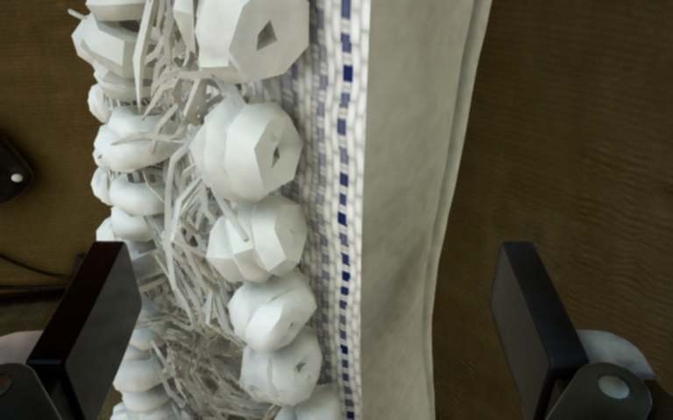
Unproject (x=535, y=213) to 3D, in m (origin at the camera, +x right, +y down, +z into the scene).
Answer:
(0.104, 0.002, 0.299)

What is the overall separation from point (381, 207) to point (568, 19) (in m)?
0.197

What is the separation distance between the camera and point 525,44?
0.273m

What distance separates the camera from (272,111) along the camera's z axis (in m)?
0.089

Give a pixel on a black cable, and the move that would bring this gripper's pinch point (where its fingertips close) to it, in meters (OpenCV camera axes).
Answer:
[43,286], offset (-0.291, 0.070, 0.430)

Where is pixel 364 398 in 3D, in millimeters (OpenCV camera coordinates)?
(7, 45, 137)

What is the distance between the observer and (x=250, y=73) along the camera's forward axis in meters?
0.077

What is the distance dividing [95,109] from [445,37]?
0.404 feet

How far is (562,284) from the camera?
0.300 metres

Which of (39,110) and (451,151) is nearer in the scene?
(451,151)

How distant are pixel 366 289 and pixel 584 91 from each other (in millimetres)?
195

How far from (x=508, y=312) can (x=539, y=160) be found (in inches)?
7.13

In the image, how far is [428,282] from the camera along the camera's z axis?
0.554 ft

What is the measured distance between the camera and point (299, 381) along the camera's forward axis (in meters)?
0.116

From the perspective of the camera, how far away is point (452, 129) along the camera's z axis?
13.4cm

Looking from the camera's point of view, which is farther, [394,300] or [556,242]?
[556,242]

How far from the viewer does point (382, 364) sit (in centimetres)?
14.4

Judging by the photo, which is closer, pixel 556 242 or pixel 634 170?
pixel 634 170
